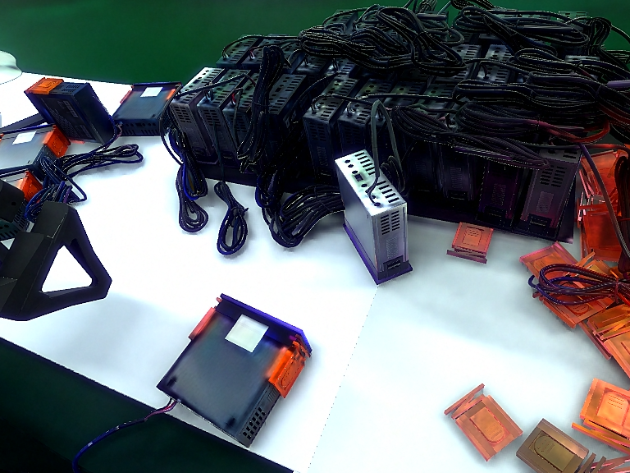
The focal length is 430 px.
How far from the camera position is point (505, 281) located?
13.22 inches

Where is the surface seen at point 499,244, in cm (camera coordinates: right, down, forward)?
(15.8, 0.7, 36.0)

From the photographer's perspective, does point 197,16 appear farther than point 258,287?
Yes

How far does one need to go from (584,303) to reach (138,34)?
87.6 centimetres

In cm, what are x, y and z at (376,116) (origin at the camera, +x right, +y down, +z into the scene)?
(5.4, -10.4, 37.0)

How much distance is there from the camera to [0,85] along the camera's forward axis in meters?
0.779

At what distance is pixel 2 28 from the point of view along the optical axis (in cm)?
101.4

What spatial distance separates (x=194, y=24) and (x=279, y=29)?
0.194 meters

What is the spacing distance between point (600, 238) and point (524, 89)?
132 millimetres

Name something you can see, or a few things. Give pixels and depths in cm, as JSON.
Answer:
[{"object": "black controller", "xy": [248, 346], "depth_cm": 30.4}]

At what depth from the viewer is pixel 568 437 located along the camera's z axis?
0.250 m

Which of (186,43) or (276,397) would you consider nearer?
(276,397)

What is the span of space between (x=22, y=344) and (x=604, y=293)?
0.465 metres

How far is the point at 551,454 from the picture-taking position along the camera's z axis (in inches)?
9.67

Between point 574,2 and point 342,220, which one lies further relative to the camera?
point 574,2

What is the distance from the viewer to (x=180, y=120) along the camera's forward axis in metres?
0.466

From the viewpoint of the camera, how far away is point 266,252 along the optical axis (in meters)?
0.402

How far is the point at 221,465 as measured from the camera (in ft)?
0.936
